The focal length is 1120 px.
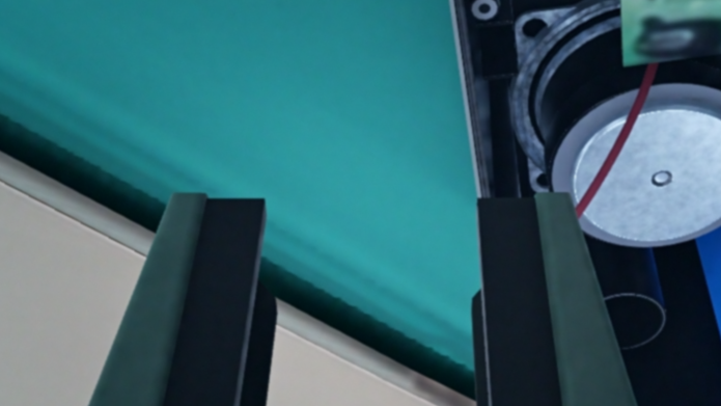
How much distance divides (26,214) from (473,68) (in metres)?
0.161

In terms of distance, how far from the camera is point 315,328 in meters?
0.366

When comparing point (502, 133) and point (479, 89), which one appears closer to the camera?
point (479, 89)

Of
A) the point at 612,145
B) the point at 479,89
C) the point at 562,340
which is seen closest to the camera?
the point at 562,340

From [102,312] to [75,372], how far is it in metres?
0.033

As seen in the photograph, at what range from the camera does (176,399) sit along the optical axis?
120 millimetres

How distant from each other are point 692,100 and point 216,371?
17.1 cm

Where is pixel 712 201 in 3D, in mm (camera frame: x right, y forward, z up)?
(88, 277, 0)

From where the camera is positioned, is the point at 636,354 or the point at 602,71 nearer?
the point at 602,71

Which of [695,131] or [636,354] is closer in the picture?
[695,131]

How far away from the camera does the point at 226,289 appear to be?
0.434 feet

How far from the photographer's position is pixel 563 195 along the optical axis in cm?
14.2

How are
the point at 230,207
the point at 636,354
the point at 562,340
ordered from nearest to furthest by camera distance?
the point at 562,340
the point at 230,207
the point at 636,354

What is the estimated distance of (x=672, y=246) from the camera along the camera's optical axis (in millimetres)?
340

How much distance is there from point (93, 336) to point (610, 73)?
19.1 cm

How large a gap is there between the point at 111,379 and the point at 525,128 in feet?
0.659

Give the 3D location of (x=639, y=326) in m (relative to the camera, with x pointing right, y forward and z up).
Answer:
(0.079, 0.316, -0.035)

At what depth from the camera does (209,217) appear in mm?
142

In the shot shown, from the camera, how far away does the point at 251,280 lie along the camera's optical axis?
5.25 inches

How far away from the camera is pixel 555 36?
0.282 metres

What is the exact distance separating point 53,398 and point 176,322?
0.910 ft

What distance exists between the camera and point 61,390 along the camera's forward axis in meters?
0.384

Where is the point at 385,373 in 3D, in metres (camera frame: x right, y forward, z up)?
(0.008, 0.377, -0.057)
